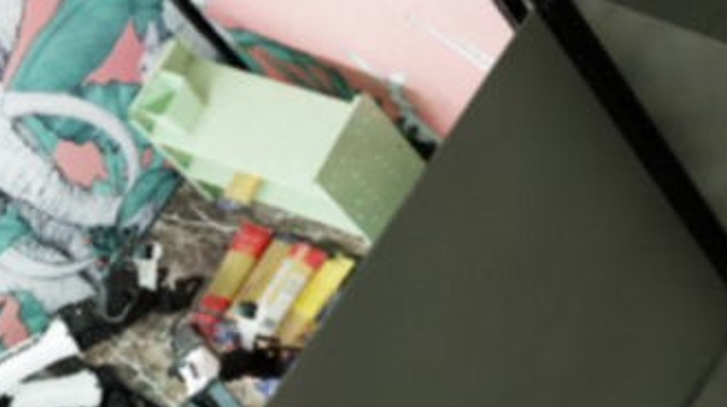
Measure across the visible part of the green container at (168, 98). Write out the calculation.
True size ≈ 11.5 cm
Edges: (149, 86), (198, 118)
Size in the image = √((198 − 149)² + (118 − 86)²) = 59 px
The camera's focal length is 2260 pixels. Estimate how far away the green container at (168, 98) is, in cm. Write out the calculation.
Depth = focal length × true size / size in the image = 2260 × 11.5 / 59 = 440.5 cm
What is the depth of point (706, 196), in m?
3.807
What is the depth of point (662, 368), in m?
4.000
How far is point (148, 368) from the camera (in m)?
4.638
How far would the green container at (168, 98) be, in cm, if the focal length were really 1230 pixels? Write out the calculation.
Depth = focal length × true size / size in the image = 1230 × 11.5 / 59 = 239.7 cm
